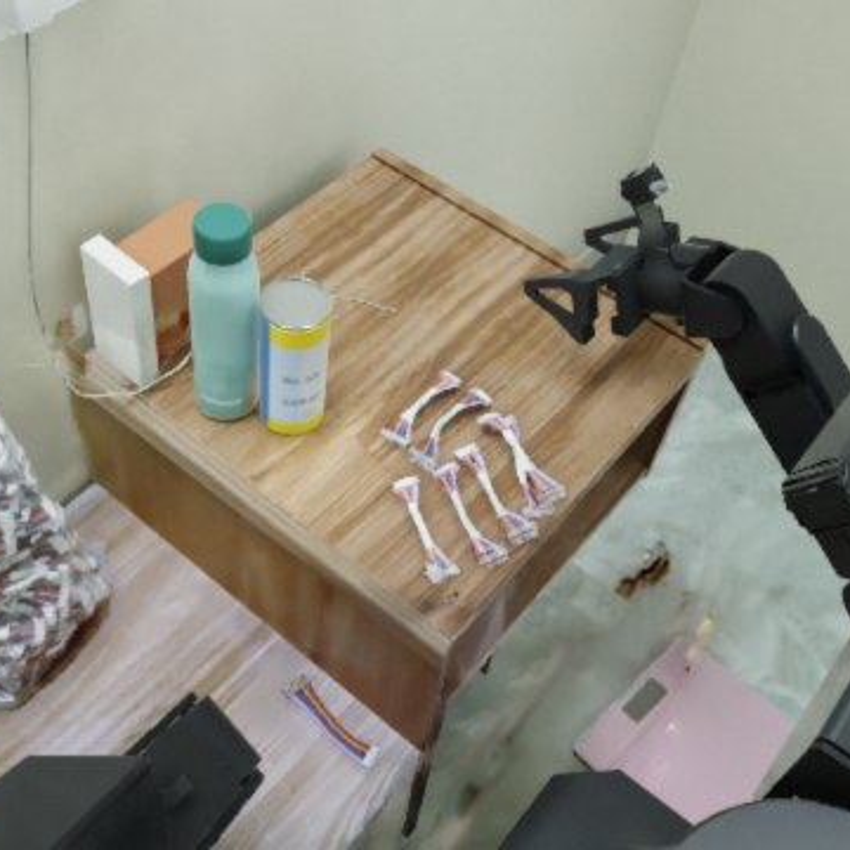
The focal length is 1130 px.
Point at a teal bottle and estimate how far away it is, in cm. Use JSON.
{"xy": [220, 324], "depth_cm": 90.7}
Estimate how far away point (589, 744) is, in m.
1.71
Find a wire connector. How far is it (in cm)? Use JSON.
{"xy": [520, 532], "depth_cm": 94.3}
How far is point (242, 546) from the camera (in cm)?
102.1
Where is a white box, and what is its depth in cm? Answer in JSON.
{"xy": [123, 338], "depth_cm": 98.1}
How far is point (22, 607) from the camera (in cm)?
98.0
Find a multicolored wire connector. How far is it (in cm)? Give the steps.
Location: (362, 756)
Opposite edges: (291, 682), (372, 763)
Size in the image = √((372 − 291)² + (763 − 682)²) = 115 px
Real size ≈ 10.7 cm
Distance = focal length × real size / size in the image = 1130 × 10.7 / 115 = 105.1 cm
